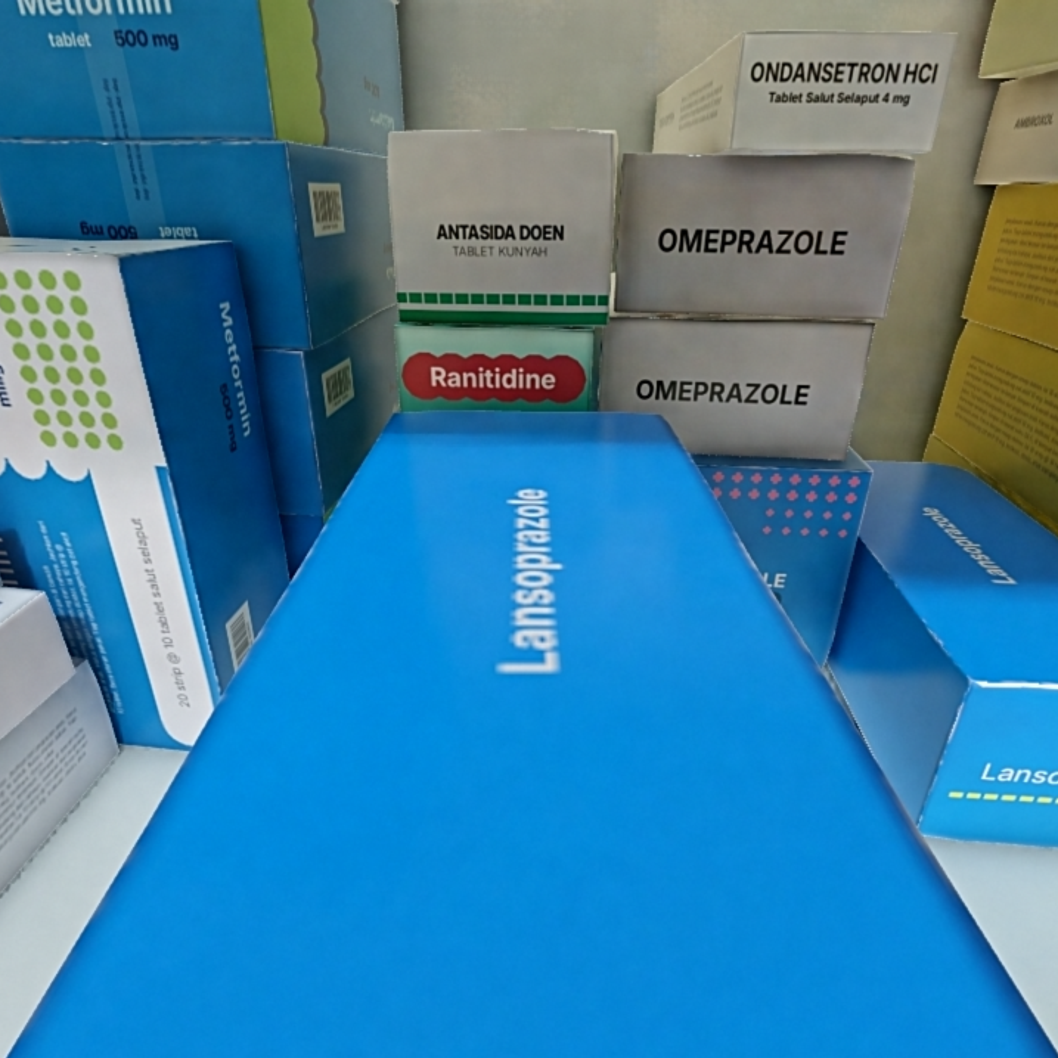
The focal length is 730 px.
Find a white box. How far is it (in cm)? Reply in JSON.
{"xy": [518, 254], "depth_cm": 22.2}
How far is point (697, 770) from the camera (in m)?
0.077
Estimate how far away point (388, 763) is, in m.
0.079
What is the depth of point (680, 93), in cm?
28.4
